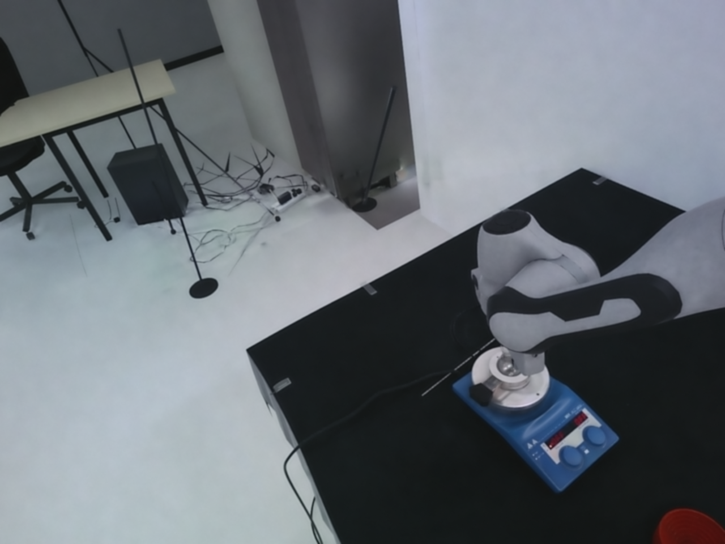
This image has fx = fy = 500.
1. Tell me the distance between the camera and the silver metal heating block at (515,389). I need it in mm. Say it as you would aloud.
Nine hundred thirty-five millimetres
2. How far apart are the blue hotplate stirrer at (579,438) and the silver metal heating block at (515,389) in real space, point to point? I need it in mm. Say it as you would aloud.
One hundred thirty-seven millimetres
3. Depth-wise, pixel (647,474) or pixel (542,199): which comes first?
Pixel (647,474)
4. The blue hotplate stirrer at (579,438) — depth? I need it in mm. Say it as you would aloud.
Nine hundred four millimetres
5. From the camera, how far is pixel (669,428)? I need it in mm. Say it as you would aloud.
Nine hundred thirty-five millimetres
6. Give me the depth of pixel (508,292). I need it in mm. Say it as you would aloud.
Six hundred sixty-seven millimetres
